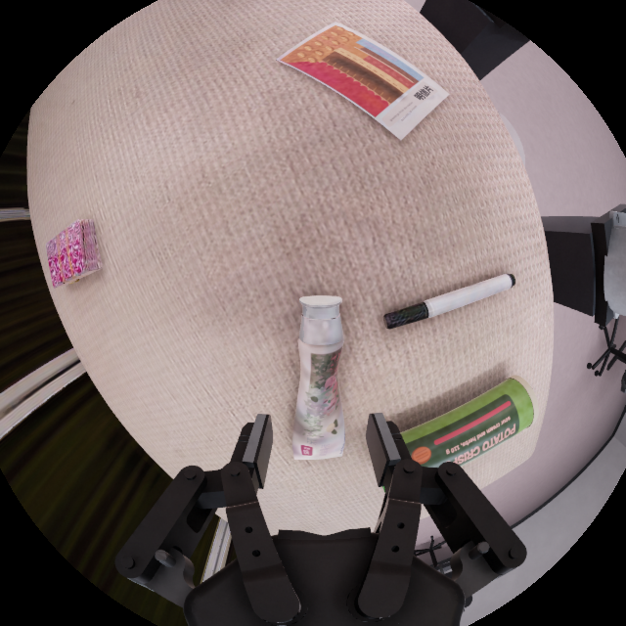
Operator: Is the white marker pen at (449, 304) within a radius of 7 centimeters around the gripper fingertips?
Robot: No.
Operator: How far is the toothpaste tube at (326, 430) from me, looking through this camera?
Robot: About 19.7 centimeters.
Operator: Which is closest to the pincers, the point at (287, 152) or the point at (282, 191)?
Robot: The point at (282, 191).
